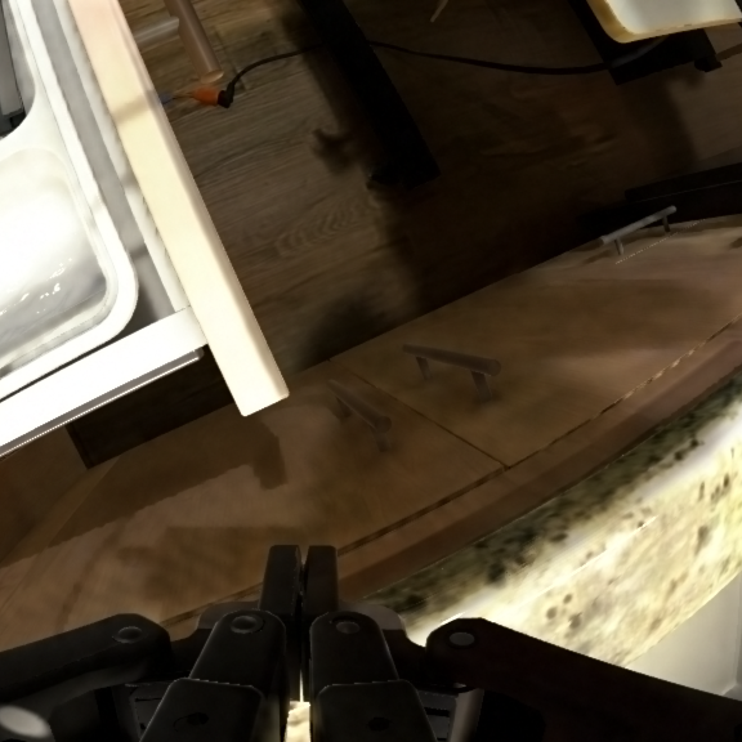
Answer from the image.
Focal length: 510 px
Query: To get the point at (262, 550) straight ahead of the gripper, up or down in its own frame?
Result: Down.
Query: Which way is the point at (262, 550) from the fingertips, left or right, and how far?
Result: Left by 3.1 centimetres.
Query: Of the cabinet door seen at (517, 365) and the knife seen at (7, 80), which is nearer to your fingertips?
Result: The knife.
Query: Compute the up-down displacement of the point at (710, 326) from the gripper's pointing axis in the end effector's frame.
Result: Up by 7.8 centimetres.
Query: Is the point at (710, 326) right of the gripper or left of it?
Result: Right.
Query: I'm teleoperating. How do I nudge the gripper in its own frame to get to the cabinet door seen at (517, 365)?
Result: Right by 17.6 centimetres; up by 4.4 centimetres; forward by 30.7 centimetres.
